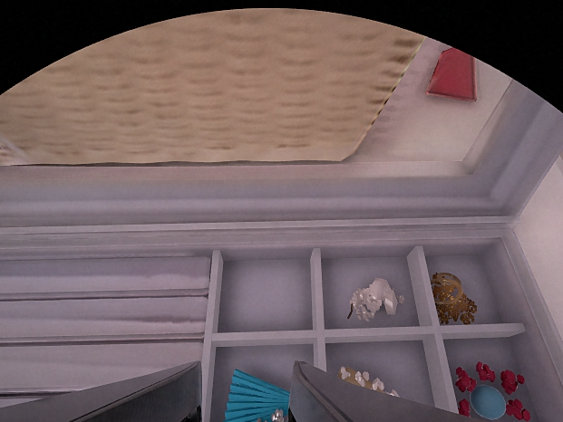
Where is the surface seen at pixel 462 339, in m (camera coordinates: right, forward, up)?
(0.093, 0.183, -0.066)

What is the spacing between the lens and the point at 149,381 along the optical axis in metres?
0.062

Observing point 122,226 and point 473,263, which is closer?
point 122,226

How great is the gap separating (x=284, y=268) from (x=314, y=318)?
34 millimetres

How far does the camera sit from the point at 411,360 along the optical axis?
17.7cm

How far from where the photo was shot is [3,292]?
6.76 inches

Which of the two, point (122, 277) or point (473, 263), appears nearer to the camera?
point (122, 277)

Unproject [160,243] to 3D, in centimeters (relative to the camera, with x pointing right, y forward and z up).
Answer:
(-6.4, 18.0, -1.7)

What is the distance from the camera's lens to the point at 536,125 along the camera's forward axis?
15.9cm

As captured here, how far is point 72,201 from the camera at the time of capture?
0.575ft

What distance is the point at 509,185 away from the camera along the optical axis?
0.597 feet

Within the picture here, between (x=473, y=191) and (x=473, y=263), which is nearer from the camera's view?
(x=473, y=191)

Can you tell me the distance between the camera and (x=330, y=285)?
0.641 feet

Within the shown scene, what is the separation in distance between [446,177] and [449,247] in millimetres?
44

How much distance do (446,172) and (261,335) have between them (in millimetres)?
121

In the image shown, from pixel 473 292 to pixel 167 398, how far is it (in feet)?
0.604

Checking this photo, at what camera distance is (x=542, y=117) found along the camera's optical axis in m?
0.156

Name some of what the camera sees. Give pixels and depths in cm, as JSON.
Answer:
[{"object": "white flower earring", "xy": [379, 287], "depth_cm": 18.4}]
